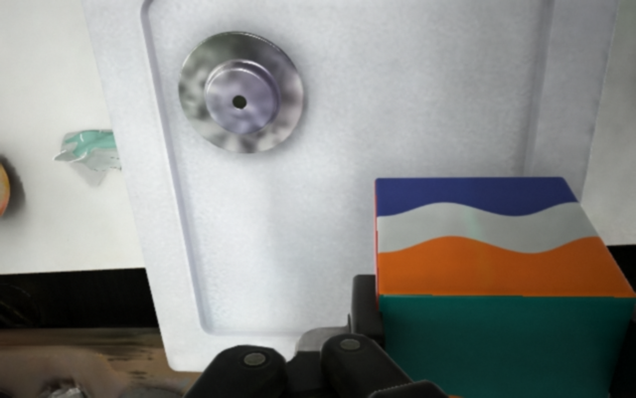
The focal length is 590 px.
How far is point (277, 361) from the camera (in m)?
0.110
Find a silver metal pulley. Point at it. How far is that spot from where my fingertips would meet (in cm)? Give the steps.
Where the fingertips would meet: pixel (475, 303), depth ≈ 16.4 cm
Silver metal pulley: pixel (249, 115), depth ≈ 20.3 cm
Forward = object depth - fingertip depth = 20.3 - 16.4 = 3.9 cm
Right of the fingertips ≈ -6.7 cm
Down from the fingertips ≈ -5.8 cm
Straight-line distance = √(forward² + right² + down²) = √(3.9² + (-6.7)² + (-5.8)²) = 9.7 cm
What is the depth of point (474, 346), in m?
0.138
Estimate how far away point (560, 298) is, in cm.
12.9
